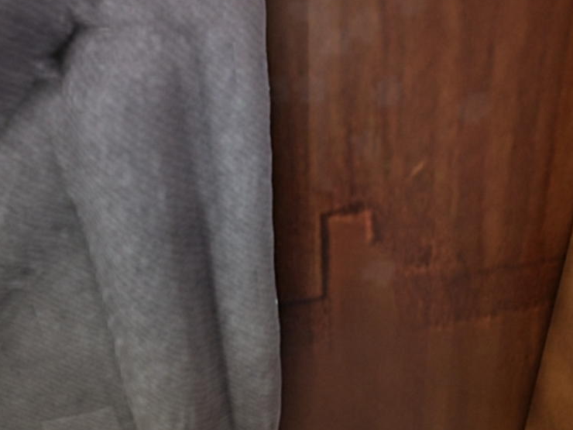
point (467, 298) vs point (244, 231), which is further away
Point (467, 298)

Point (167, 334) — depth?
7.6 cm

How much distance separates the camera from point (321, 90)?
9.4 cm

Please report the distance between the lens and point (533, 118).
10.5 cm

